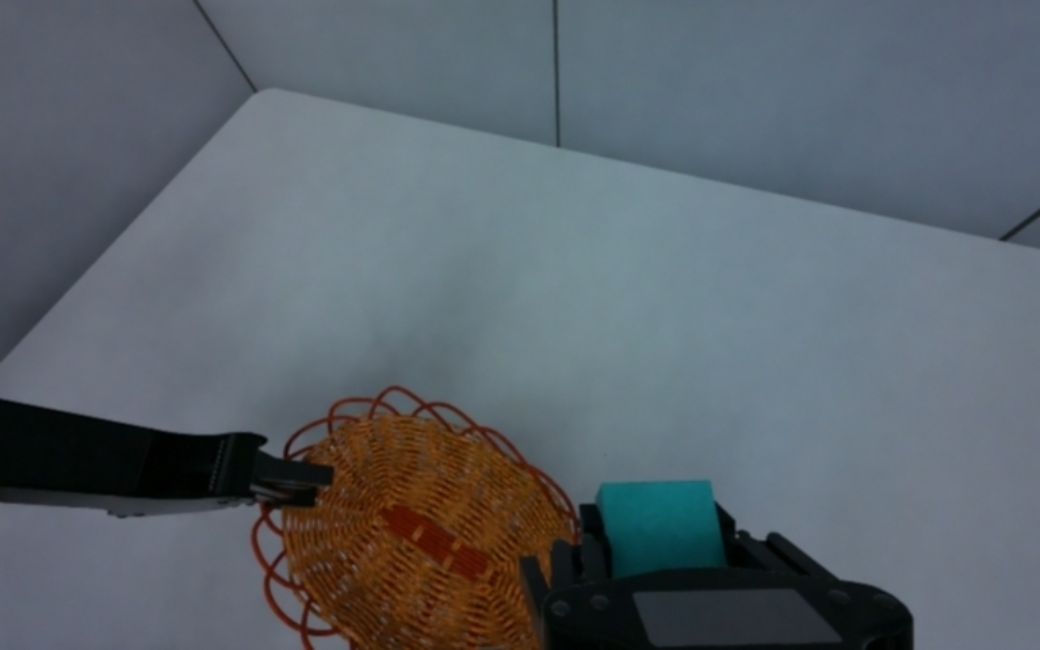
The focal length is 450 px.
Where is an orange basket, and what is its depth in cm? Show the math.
Position in the image: (494, 587)
Opposite edges: (258, 517), (576, 517)
Span in pixels = 576 - 258 = 318 px
Physical span: about 16.4 cm
Distance = focal length * physical span / span in pixels = 450 * 16.4 / 318 = 23.2 cm
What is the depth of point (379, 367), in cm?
38.9
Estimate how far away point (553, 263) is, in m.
0.421
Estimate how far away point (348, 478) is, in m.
0.273
